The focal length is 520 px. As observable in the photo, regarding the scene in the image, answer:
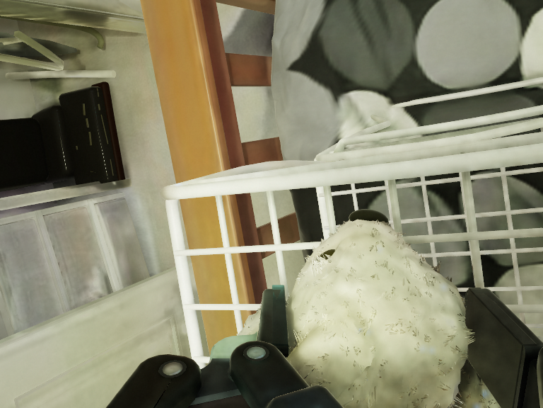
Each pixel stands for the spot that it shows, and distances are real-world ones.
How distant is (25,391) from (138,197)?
0.881 m

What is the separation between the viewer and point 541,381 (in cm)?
11.0

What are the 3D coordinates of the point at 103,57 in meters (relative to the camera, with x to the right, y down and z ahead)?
(-0.612, -0.534, 1.881)

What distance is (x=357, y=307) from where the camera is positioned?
131 mm

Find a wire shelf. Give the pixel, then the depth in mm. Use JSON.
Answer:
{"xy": [495, 156], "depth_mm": 162}

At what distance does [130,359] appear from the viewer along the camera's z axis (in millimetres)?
1420

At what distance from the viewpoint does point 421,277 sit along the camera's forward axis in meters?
0.146

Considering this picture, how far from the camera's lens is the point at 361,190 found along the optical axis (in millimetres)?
397

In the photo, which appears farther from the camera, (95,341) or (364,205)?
(95,341)

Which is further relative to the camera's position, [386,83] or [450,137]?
[386,83]

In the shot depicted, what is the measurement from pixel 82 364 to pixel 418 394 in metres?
1.319

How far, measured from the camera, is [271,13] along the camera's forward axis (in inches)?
27.26

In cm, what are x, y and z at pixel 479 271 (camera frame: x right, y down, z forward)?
(7.5, 2.4, 18.7)

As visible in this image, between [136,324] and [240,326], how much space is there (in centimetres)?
129.0

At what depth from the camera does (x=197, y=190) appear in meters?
0.218

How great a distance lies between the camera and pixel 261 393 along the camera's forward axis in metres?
0.103

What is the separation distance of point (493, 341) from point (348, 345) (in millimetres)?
47

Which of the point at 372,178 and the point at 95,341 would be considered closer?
the point at 372,178
